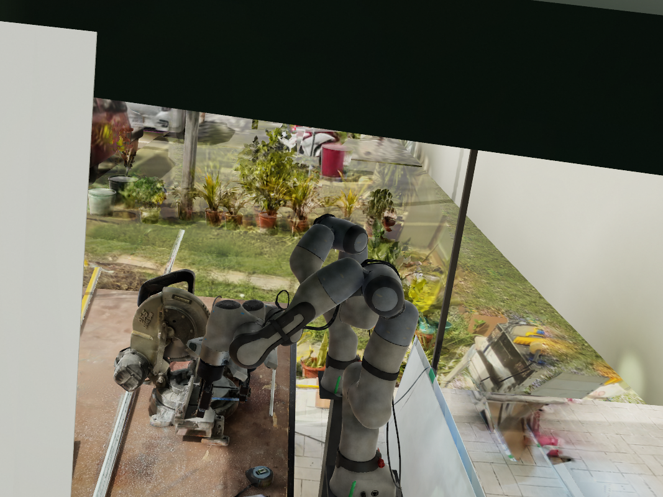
distance from camera to the long metal profile at (122, 419) ... 2.2 m
the point at (112, 420) / the tape measure at (257, 479) distance ... 0.6 m
direct distance the point at (189, 315)–the long metal profile at (122, 419) ... 0.4 m
distance the point at (159, 431) to the point at (392, 268) ... 1.0 m
estimated depth of the tape measure at (257, 479) ... 1.9 m
sensor-to-point at (288, 469) distance ... 2.0 m
